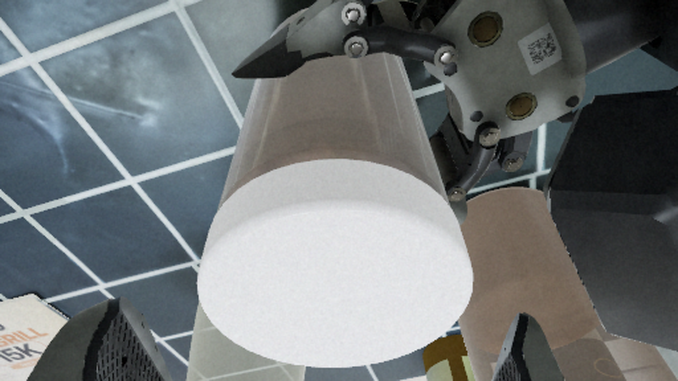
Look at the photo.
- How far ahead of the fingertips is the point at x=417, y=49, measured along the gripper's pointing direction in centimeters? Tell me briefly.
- Around 6.9 cm forward.
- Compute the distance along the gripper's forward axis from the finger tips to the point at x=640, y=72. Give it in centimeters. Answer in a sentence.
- That'd be 17.9 cm.
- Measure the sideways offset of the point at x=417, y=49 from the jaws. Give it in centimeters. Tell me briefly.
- Close to 3.1 cm to the right.
